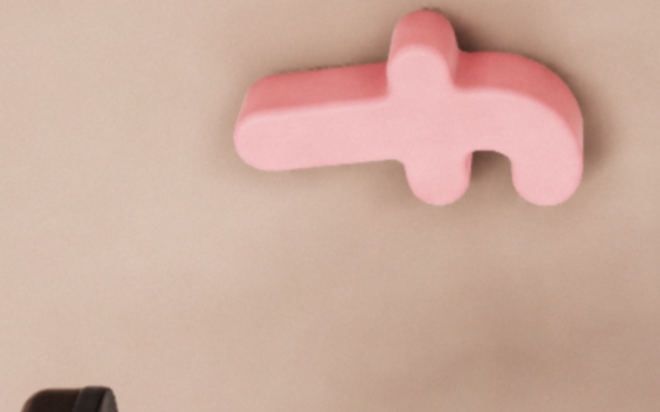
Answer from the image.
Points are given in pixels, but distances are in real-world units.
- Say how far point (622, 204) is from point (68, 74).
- Straight-line distance, point (622, 204) to point (68, 74): 2.3 inches.
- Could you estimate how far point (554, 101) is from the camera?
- The camera is separated from point (554, 101) by 6.5 inches.
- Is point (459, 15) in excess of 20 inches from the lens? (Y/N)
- N
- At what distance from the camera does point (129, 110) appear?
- In this image, the depth of point (129, 110) is roughly 7.1 inches.
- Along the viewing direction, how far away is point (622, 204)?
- The camera sees point (622, 204) at a depth of 7.0 inches.
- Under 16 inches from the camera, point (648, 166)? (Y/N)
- Y
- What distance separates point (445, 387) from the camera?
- The estimated depth of point (445, 387) from the camera is 7.7 inches.
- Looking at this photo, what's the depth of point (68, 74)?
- In camera coordinates, point (68, 74) has a depth of 7.0 inches.
